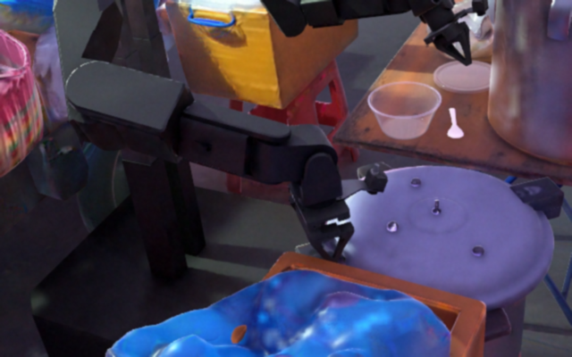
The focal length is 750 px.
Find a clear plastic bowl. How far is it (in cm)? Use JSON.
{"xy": [416, 108], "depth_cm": 150.1}
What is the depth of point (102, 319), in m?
1.804
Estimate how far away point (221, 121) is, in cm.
100.8
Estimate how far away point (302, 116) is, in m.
2.359
